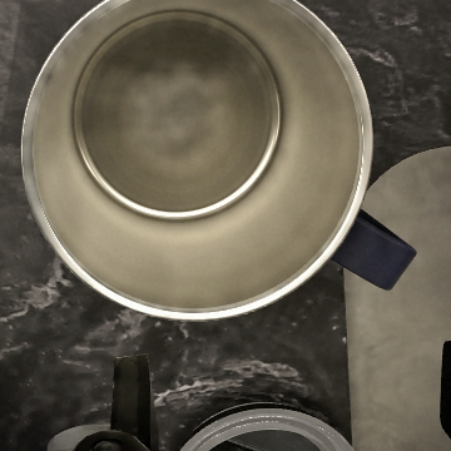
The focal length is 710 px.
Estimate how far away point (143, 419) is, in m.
0.130
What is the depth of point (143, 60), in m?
0.253
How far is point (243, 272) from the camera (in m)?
0.211
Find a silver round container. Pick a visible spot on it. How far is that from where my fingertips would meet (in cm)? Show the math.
Where the fingertips would meet: at (288, 375), depth ≈ 16.9 cm
Silver round container: at (181, 188), depth ≈ 26.5 cm
Forward = object depth − fingertip depth = 26.5 − 16.9 = 9.6 cm
Right of the fingertips ≈ -2.2 cm
Down from the fingertips ≈ -4.9 cm
Distance = √(forward² + right² + down²) = √(9.6² + (-2.2)² + (-4.9)²) = 11.0 cm
